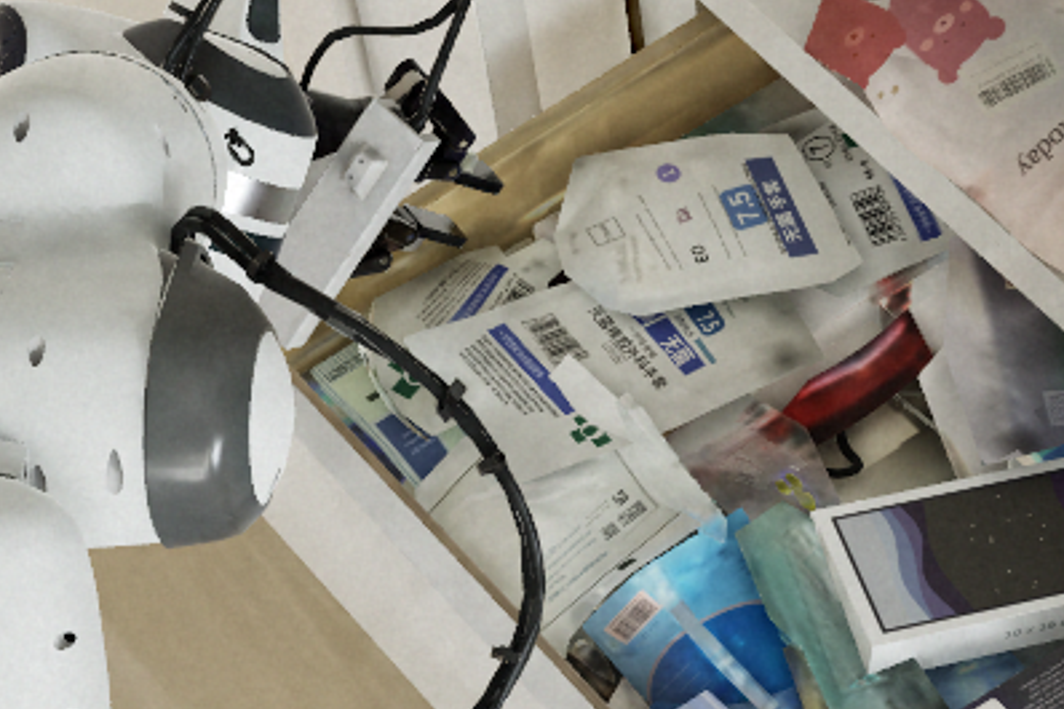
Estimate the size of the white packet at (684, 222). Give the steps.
Actual size ≈ 15.6 cm
Opposite edges: (556, 245), (825, 198)
Size in pixels = √((825 - 556)² + (245 - 198)²) = 273 px
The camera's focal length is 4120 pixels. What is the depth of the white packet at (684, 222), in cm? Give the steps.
Depth = focal length × actual size / size in pixels = 4120 × 15.6 / 273 = 235.4 cm
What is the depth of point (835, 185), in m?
2.354
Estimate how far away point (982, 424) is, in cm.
220.0
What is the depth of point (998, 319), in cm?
226.0
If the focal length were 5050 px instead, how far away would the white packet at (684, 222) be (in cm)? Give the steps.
Depth = focal length × actual size / size in pixels = 5050 × 15.6 / 273 = 288.6 cm
